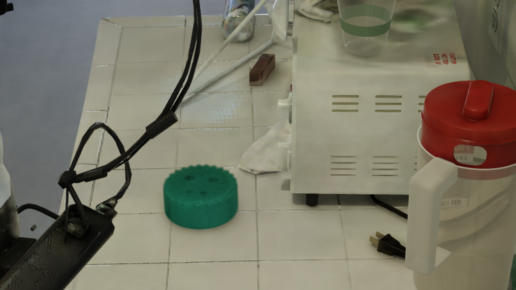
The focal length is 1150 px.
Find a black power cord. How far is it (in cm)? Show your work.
Location: (387, 244)
Endpoints: (386, 254), (390, 234)
Apparent size = √((390 − 386)² + (254 − 234)²) = 20 px
Real size ≈ 2.6 cm
Depth = focal length × real size / apparent size = 1150 × 2.6 / 20 = 149.5 cm
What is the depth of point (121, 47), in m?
1.98
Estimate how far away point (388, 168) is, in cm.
150.1
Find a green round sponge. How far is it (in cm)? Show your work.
Location: (202, 200)
Endpoints: (162, 197), (238, 195)
Apparent size = √((238 − 162)² + (197 − 195)²) = 76 px
Real size ≈ 10.0 cm
Depth = focal length × real size / apparent size = 1150 × 10.0 / 76 = 151.3 cm
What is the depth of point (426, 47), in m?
1.51
